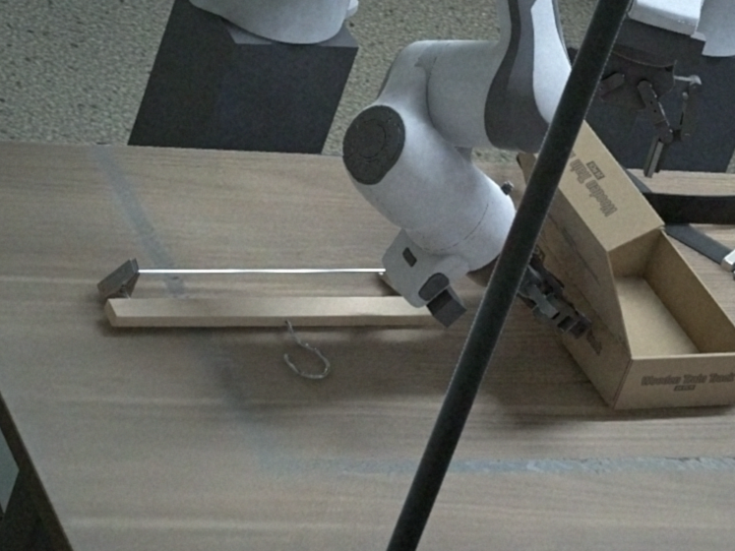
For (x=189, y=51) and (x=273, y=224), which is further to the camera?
(x=189, y=51)

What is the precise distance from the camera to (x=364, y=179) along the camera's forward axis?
425.2 centimetres

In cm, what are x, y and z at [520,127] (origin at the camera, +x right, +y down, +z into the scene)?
(13.5, -13.1, 424.4)

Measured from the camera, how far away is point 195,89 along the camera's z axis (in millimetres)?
4880

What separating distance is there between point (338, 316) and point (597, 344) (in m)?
0.248

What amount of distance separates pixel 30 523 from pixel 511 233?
2.333 feet

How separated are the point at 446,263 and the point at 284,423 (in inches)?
8.25

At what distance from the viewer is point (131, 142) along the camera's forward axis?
5.009 m

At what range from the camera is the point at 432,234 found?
431.1 centimetres

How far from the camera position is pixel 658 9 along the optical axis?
4438 mm

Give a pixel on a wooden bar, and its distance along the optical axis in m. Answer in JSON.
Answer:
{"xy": [174, 308], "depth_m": 4.343}

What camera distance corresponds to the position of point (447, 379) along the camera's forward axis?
4.420m

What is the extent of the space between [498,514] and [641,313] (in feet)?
1.341

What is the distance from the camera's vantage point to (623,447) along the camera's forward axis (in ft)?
14.487

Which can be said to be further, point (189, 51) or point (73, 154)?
point (189, 51)

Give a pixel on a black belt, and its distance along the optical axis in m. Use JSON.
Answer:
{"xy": [676, 207], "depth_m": 4.745}

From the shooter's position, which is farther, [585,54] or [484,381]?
[484,381]

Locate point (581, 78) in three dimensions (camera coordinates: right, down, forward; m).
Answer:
(0.161, -0.149, 3.622)

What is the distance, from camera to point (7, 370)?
422.3cm
